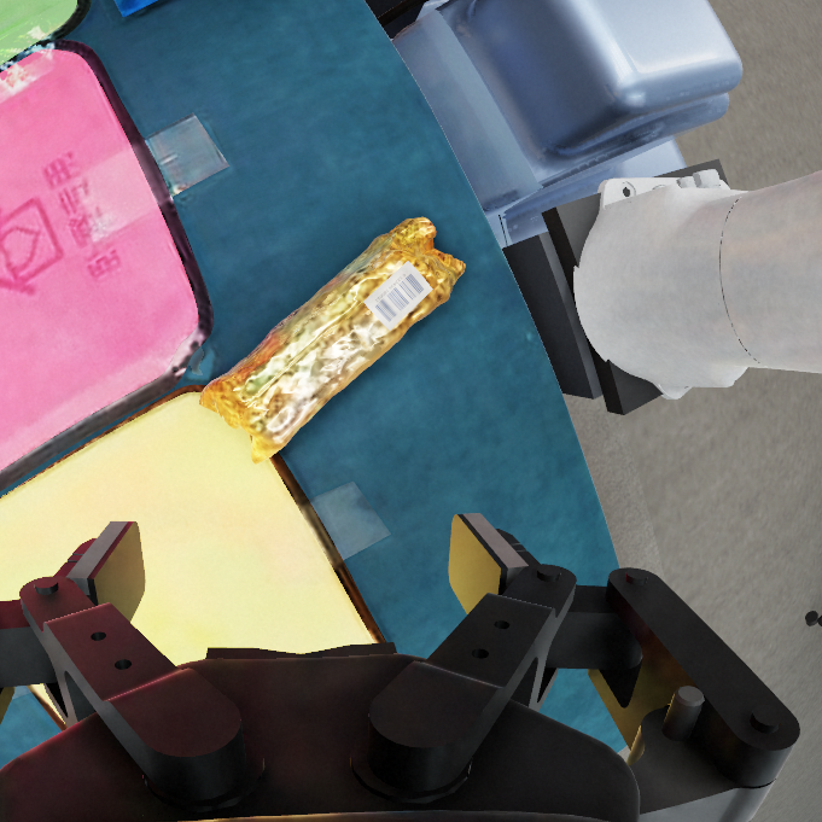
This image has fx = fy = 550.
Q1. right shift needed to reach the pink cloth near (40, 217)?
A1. no

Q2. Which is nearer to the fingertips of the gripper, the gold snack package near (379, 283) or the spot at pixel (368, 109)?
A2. Checking the gold snack package near (379, 283) against the spot at pixel (368, 109), the one nearer my gripper is the gold snack package near (379, 283).

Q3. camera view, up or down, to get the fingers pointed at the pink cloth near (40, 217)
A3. Aiming the end effector at the pink cloth near (40, 217) requires, in the camera image, a move up.

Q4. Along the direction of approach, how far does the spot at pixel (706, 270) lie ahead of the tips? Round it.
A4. The forward distance from the fingertips along the gripper's pointing direction to the spot at pixel (706, 270) is 11 cm.

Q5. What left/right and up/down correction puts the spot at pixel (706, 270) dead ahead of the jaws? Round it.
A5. Getting the TCP in line with the spot at pixel (706, 270) takes 23 cm right and 10 cm up.

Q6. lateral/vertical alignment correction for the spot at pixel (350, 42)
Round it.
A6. You point straight at the spot at pixel (350, 42) after moving 4 cm right and 28 cm up.

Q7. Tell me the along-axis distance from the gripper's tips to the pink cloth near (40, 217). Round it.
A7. The remaining forward travel before the fingers are even with the pink cloth near (40, 217) is 24 cm.

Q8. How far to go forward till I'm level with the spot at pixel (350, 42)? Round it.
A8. To be level with the spot at pixel (350, 42), the gripper must still advance 26 cm.

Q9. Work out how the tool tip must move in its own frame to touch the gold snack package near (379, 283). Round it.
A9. Measured from the fingertips in the tool frame, the gold snack package near (379, 283) lies 5 cm right, 8 cm up and 20 cm forward.

